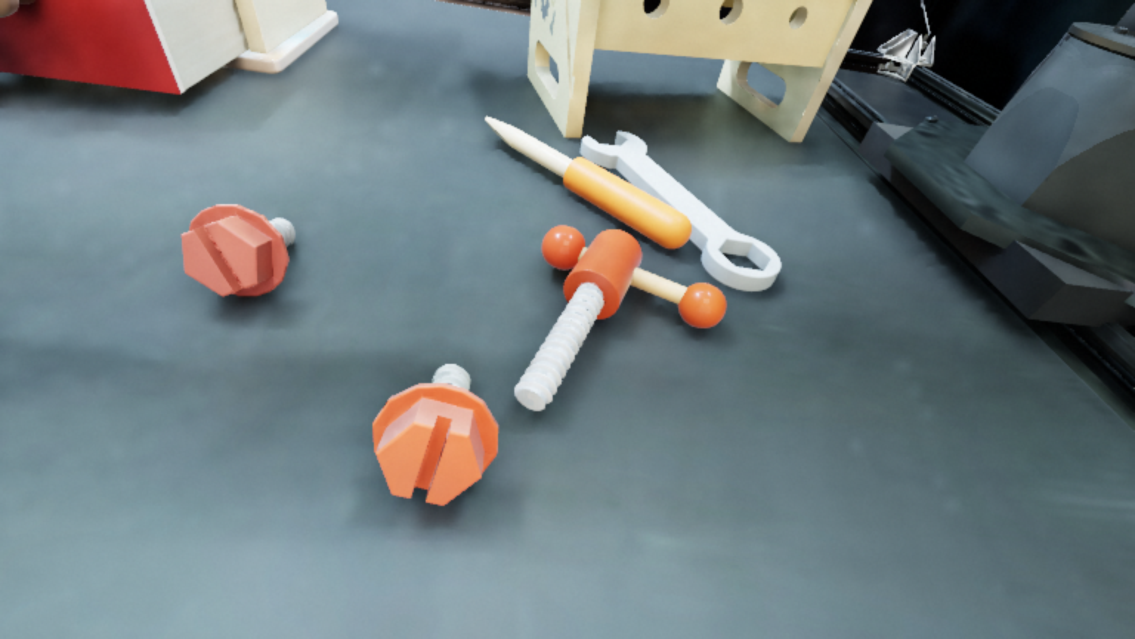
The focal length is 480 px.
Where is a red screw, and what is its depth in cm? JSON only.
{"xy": [413, 434], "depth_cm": 11.9}
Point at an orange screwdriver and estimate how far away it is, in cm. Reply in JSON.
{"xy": [608, 193], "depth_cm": 25.5}
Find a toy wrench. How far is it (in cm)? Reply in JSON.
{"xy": [757, 252], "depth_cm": 24.7}
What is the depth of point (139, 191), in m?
0.223
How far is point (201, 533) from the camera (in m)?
0.124
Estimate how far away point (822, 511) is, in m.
0.153
